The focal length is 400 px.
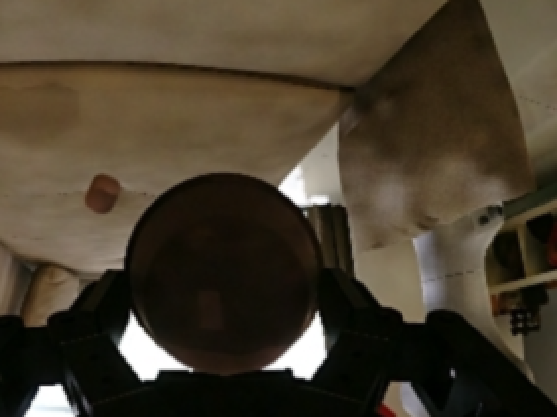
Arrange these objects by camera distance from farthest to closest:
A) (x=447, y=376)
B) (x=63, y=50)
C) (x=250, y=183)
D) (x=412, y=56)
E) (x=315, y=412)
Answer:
(x=412, y=56) > (x=63, y=50) > (x=250, y=183) > (x=447, y=376) > (x=315, y=412)

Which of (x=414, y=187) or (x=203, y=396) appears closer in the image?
(x=203, y=396)

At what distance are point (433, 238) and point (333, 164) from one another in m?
1.05

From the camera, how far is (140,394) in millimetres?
62

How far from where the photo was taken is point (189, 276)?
0.390 feet

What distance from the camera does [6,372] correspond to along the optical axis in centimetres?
8.6

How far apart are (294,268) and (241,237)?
0.02m

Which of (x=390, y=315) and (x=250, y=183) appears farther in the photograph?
(x=250, y=183)

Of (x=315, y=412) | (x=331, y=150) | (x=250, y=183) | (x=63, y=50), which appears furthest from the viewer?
(x=331, y=150)

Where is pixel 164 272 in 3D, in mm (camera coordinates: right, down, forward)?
(-35, 20, 118)

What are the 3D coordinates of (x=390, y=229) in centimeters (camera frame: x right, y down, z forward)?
(14.2, 2.6, 48.8)

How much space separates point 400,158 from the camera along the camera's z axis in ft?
1.36

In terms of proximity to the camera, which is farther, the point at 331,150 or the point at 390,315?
the point at 331,150

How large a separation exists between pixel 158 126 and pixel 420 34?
31.9cm

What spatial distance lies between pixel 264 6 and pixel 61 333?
28.3 cm

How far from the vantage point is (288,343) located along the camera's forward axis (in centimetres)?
12.6

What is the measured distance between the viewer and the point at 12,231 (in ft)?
2.39

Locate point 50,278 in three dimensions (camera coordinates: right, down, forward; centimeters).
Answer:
(-65.9, 21.1, 101.0)

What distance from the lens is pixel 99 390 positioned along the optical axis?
2.52 inches

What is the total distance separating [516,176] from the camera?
12.83 inches

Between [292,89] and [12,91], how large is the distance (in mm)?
309

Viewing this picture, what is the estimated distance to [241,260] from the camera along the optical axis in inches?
4.76

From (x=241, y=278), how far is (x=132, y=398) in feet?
0.21
